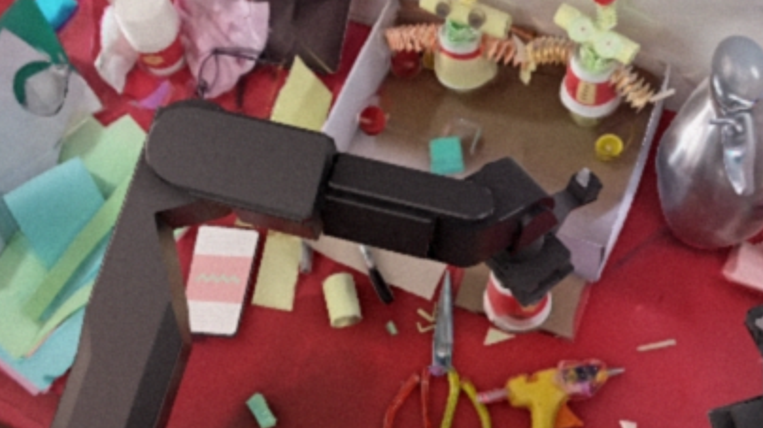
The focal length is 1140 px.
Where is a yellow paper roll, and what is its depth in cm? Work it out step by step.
Pixel: (333, 289)
Edges: (336, 273), (347, 326)
Apparent span = sqrt((347 - 336)^2 + (326 - 273)^2) = 54 px
Physical span ≈ 6.4 cm
Depth = focal length * physical span / apparent span = 1140 * 6.4 / 54 = 135.1 cm
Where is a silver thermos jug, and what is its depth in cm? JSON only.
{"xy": [726, 181], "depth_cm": 122.6}
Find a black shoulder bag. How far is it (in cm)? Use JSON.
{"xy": [289, 19], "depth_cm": 151.1}
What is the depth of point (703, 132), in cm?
121.8
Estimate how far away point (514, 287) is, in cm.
113.9
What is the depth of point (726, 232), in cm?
127.7
